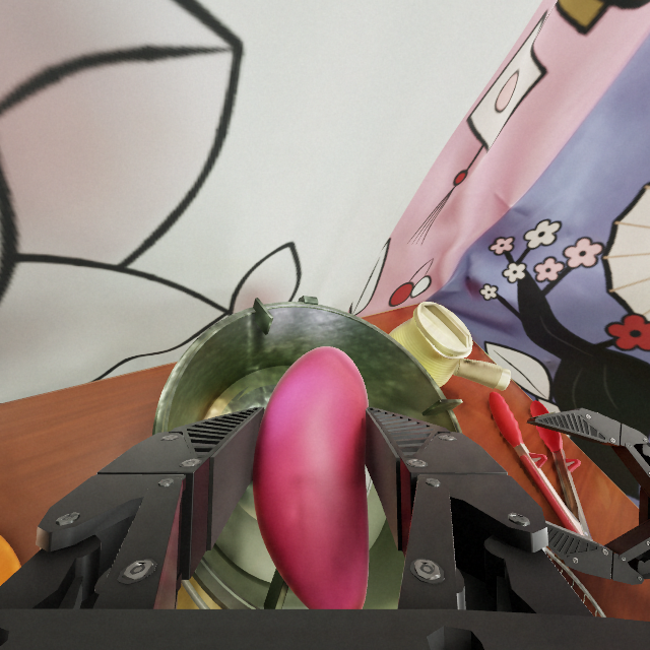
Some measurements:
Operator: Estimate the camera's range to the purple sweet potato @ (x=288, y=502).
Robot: 101 millimeters
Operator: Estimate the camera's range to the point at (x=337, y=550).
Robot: 98 millimeters
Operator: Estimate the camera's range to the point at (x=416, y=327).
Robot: 405 millimeters
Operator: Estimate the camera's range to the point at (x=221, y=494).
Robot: 85 millimeters
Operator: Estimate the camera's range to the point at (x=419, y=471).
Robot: 69 millimeters
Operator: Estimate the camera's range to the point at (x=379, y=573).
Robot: 190 millimeters
